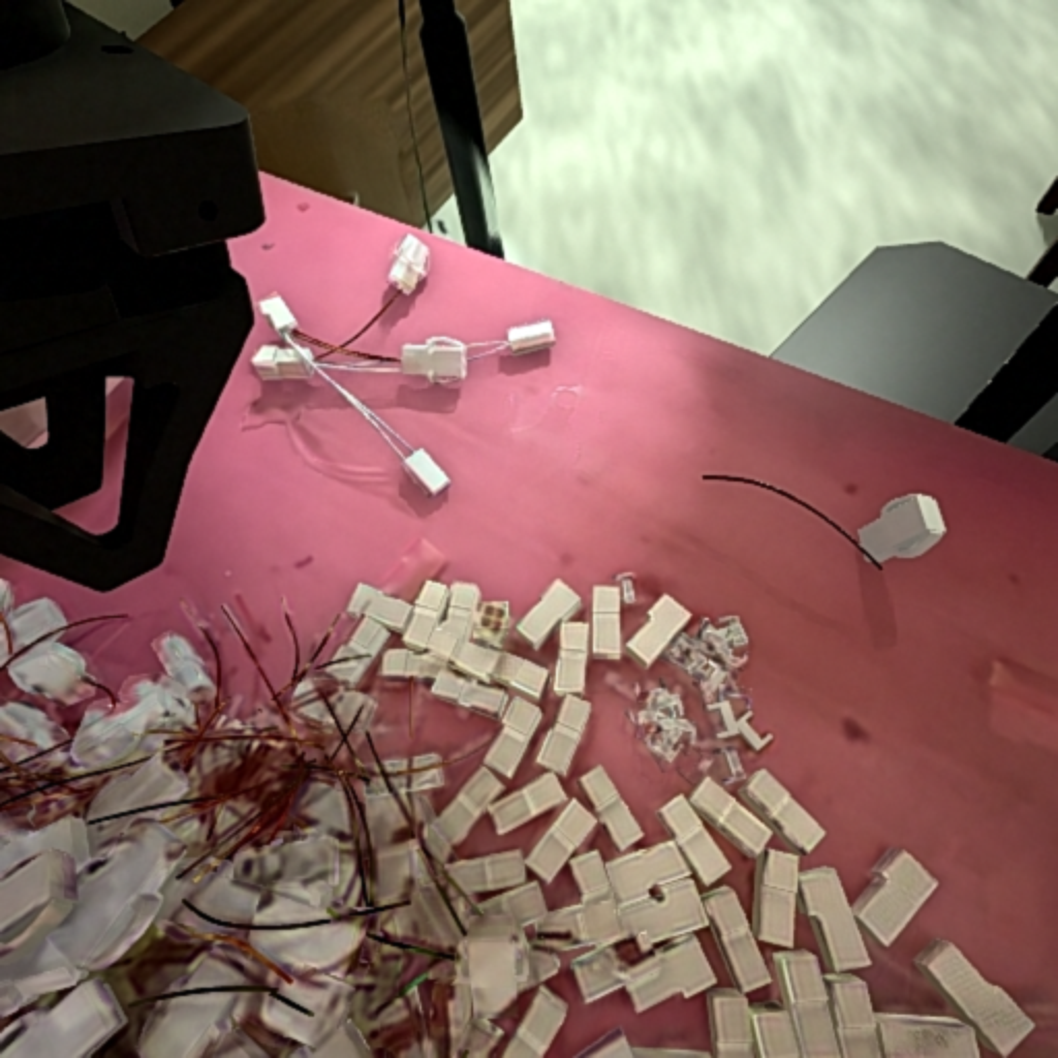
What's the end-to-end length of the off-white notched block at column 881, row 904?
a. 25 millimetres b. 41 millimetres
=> a
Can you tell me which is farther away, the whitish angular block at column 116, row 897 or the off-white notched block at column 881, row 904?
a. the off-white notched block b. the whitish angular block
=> a
